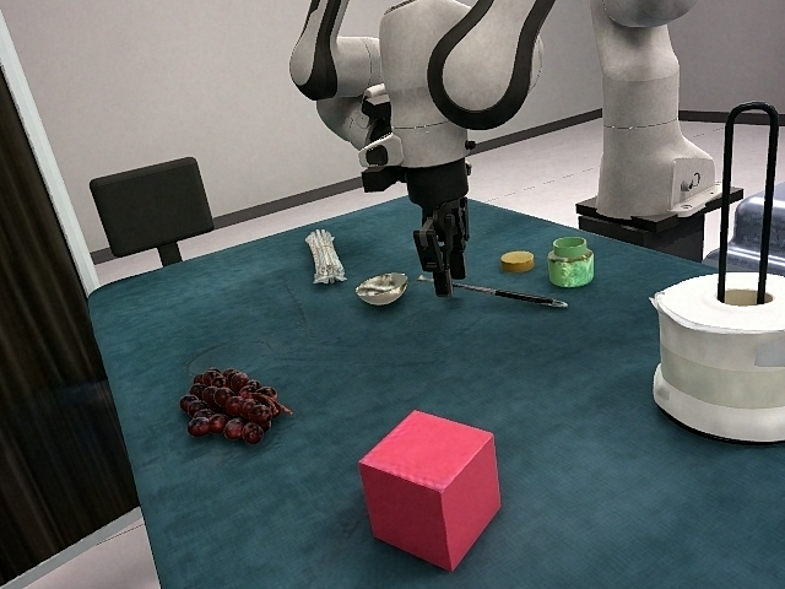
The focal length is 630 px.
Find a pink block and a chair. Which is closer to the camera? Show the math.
Pink block: at (422, 508), depth ~ 42.9 cm
Chair: at (139, 205), depth ~ 154.7 cm
Depths: 42.9 < 154.7
Closer to the camera: pink block
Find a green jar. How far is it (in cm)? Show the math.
Position in the image: (569, 273)
Opposite edges: (548, 261), (593, 261)
Apparent size = 593 - 548 = 45 px
Real size ~ 5.6 cm
Depth = focal length * real size / apparent size = 630 * 5.6 / 45 = 78.4 cm
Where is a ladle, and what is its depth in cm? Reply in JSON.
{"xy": [383, 287], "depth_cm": 89.9}
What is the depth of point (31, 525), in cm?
138.8
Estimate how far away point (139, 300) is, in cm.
103.8
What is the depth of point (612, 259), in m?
0.893
